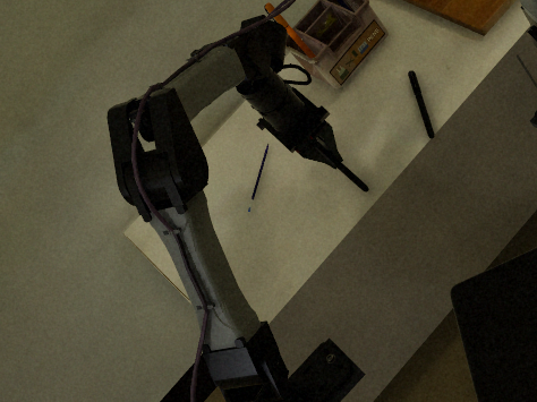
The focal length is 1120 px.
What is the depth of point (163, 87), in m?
1.363
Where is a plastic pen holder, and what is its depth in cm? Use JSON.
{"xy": [333, 49], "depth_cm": 181.8}
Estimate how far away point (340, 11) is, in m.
1.820
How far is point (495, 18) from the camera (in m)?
1.728
